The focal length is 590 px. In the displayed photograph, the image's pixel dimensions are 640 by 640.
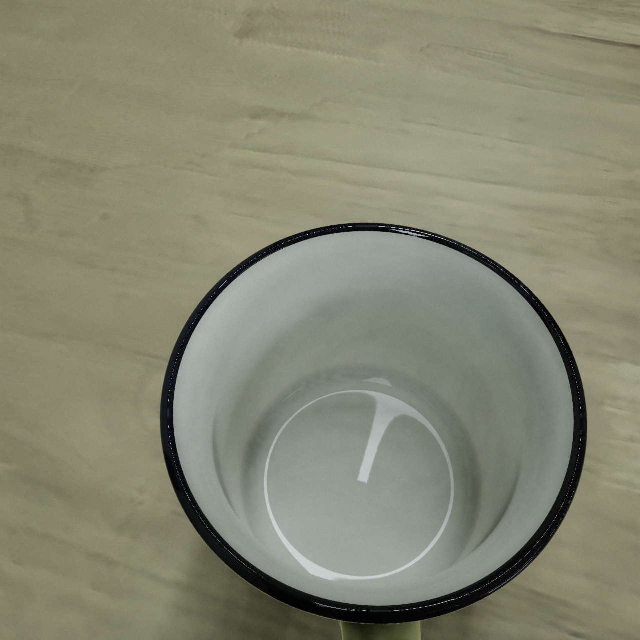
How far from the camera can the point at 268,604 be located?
0.191 metres

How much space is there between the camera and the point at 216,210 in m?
0.273

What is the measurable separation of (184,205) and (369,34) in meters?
0.154

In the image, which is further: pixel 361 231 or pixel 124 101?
pixel 124 101

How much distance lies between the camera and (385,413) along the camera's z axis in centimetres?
21.1

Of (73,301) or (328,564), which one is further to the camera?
(73,301)

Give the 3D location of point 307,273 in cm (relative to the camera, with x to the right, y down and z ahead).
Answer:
(-0.3, -1.3, 16.2)

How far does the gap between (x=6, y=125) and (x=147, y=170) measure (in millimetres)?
85

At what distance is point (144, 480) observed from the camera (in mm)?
211

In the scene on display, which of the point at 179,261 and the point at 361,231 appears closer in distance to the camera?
the point at 361,231

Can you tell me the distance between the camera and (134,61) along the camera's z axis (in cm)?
32.8

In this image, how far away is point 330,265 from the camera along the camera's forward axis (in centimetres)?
16.2

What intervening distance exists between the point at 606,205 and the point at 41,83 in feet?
0.971

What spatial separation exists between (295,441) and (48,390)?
3.97 inches

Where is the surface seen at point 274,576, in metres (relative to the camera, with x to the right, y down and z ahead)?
(-0.009, 0.050, 0.116)

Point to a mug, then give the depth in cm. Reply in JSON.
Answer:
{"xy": [299, 450], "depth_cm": 20.4}

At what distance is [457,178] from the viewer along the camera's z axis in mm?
280

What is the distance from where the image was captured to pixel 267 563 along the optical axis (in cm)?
11.9
